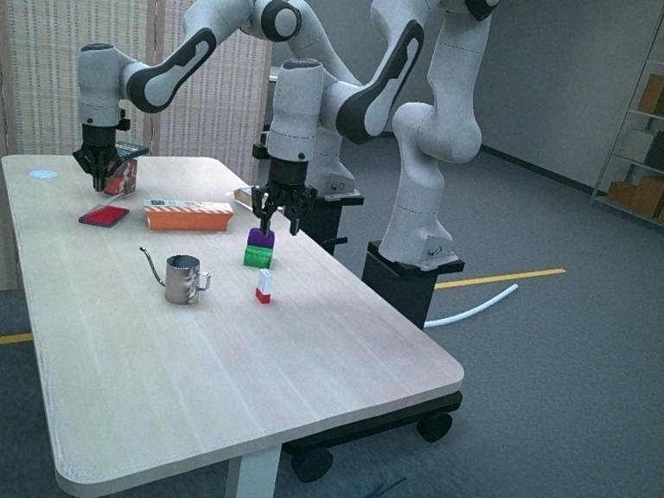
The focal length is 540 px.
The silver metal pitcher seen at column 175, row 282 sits 3.4 feet from the camera.
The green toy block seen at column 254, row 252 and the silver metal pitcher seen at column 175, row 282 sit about 0.8 feet from each other.
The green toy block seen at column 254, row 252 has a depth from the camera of 4.2 feet.
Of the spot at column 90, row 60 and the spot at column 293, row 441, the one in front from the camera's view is the spot at column 90, row 60.
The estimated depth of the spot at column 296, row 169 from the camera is 3.4 feet.
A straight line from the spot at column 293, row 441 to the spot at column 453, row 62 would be 3.6 feet long.
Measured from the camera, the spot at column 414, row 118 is 4.3 feet away.
